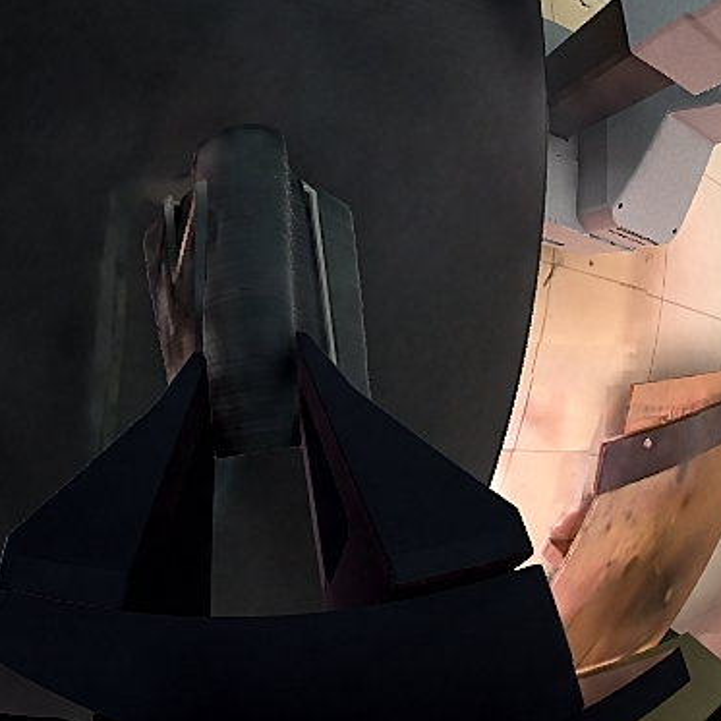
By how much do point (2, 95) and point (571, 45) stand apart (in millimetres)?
809

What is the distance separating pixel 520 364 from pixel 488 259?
6.6 centimetres

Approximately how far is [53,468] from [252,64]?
0.269 m

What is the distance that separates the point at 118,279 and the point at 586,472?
4.567ft

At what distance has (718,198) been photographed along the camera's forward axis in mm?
1198

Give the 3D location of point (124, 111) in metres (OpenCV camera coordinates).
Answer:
(-0.128, -0.136, 0.180)

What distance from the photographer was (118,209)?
19.1 cm

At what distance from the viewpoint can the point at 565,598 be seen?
117.9cm

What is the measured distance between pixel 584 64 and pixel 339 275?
69.3 cm

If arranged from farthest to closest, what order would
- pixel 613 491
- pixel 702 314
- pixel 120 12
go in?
1. pixel 702 314
2. pixel 613 491
3. pixel 120 12

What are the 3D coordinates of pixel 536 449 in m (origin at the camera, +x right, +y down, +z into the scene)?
(0.507, 0.267, 1.156)

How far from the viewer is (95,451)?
8.30 inches

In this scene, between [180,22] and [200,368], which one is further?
[180,22]

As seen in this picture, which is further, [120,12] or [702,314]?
[702,314]

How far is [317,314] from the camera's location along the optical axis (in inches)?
5.03

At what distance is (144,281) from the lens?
0.657 ft

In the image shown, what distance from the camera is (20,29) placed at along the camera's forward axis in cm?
15.0

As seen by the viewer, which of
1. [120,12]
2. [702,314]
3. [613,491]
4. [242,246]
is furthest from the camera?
[702,314]

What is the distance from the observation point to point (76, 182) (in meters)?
0.182

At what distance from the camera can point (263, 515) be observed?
23.5cm

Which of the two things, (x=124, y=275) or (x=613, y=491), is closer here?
(x=124, y=275)

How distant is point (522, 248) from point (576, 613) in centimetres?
153.7

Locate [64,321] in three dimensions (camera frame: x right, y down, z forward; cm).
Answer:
(-16.1, -1.5, 19.5)
